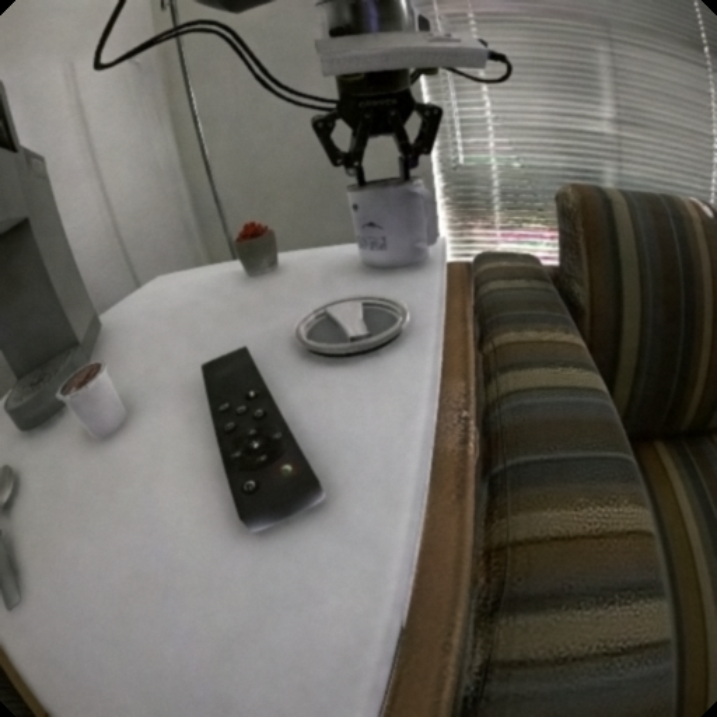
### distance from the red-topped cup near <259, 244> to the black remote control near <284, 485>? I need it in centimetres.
37.5

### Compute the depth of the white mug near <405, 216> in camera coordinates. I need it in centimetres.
34.7

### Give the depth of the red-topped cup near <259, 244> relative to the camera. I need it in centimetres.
43.3

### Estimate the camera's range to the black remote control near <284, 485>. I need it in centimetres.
14.0

